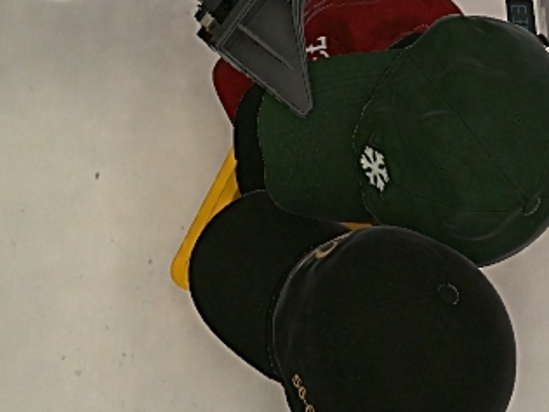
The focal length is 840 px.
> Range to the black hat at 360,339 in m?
around 0.547 m
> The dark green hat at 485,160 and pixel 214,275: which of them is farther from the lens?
pixel 214,275
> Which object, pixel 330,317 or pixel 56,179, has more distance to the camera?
pixel 56,179
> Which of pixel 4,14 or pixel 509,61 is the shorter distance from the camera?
pixel 509,61
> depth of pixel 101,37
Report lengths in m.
around 0.932 m
